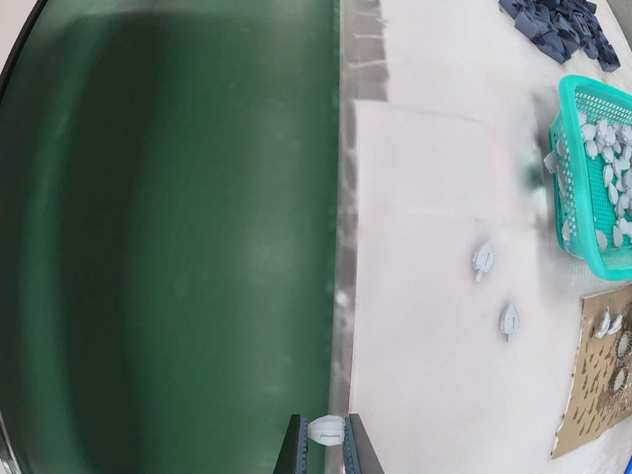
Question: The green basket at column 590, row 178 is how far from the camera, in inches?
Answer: 7.6 inches

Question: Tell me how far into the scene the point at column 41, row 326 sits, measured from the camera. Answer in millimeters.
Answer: 189 millimeters

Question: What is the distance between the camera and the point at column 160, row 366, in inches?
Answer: 7.4 inches

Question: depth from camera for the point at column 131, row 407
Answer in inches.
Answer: 7.3 inches

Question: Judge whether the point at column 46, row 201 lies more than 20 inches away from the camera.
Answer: nope

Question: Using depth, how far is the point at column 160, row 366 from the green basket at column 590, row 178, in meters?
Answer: 0.392 meters

